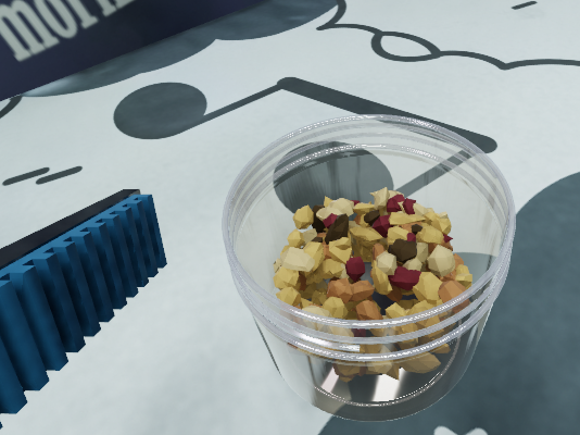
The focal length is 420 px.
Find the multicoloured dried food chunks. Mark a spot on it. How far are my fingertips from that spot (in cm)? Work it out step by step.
Where the fingertips would meet: pixel (372, 226), depth ≈ 8.7 cm
Multicoloured dried food chunks: pixel (393, 276), depth ≈ 13.2 cm
Ahead = object depth − fingertip depth = 13.2 − 8.7 = 4.5 cm
Right of the fingertips ≈ 0.9 cm
Down from the fingertips ≈ 1.5 cm
Total distance = √(ahead² + right² + down²) = √(4.5² + 0.9² + 1.5²) = 4.8 cm
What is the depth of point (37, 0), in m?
0.27
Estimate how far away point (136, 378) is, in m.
0.15
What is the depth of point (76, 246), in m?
0.07
